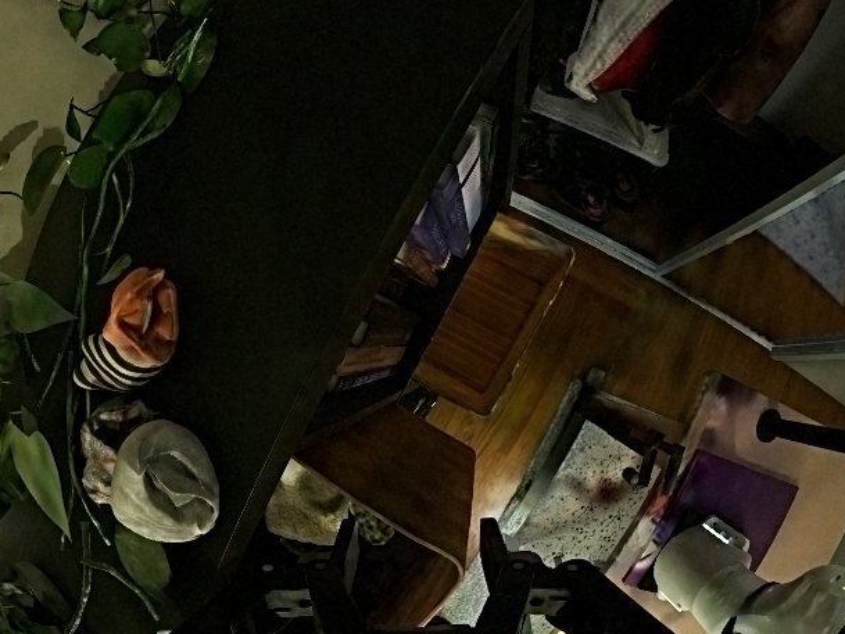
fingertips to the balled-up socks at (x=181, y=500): 142 mm
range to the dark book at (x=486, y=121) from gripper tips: 349 mm
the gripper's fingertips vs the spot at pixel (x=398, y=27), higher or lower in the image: lower
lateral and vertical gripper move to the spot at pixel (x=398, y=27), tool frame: 14 mm to the left, then 305 mm up
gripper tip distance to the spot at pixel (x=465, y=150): 318 mm
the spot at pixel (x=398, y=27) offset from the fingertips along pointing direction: 49 mm
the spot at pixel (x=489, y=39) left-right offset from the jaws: 47 mm to the right
